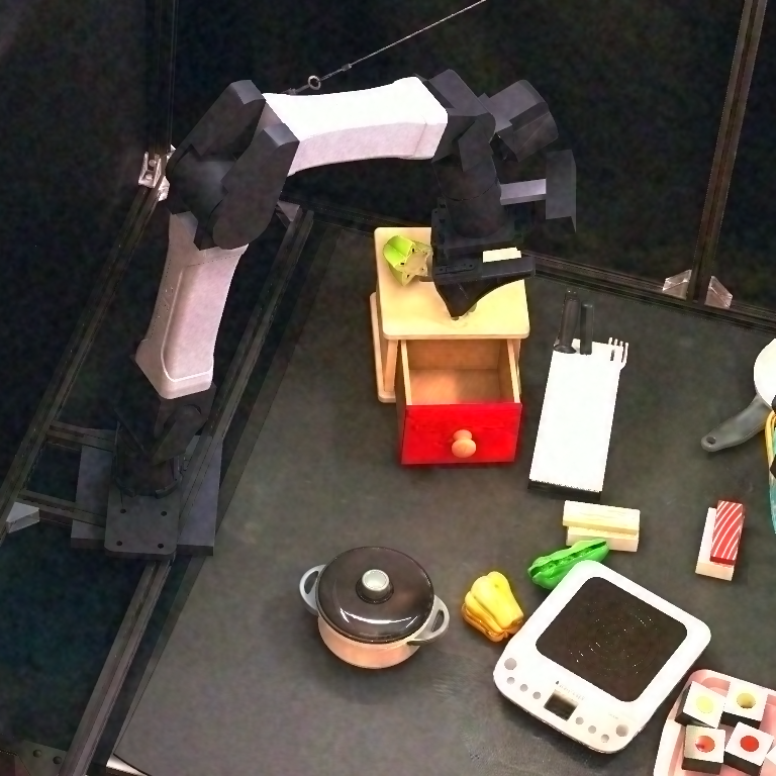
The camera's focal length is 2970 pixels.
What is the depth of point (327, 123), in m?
2.685
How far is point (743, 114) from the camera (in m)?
2.956
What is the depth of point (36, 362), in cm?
306.0
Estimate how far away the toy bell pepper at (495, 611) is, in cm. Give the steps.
True size ≈ 5.7 cm
Edge pixels: (478, 578), (505, 630)
Size in pixels = √((505 − 478)² + (630 − 578)²) = 59 px
Depth = focal length × true size / size in pixels = 2970 × 5.7 / 59 = 286.9 cm
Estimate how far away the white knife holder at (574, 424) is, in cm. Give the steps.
True size ≈ 14.9 cm
Edge pixels: (563, 495), (587, 354)
Size in pixels = √((587 − 563)² + (495 − 354)²) = 143 px
Depth = focal length × true size / size in pixels = 2970 × 14.9 / 143 = 309.5 cm
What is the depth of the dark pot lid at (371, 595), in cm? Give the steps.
True size ≈ 11.4 cm
Edge pixels: (315, 595), (434, 595)
Size in pixels = 434 − 315 = 119 px
Depth = focal length × true size / size in pixels = 2970 × 11.4 / 119 = 284.5 cm
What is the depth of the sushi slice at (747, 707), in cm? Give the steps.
True size ≈ 3.7 cm
Edge pixels: (725, 702), (763, 711)
Size in pixels = √((763 − 725)² + (711 − 702)²) = 39 px
Depth = focal length × true size / size in pixels = 2970 × 3.7 / 39 = 281.8 cm
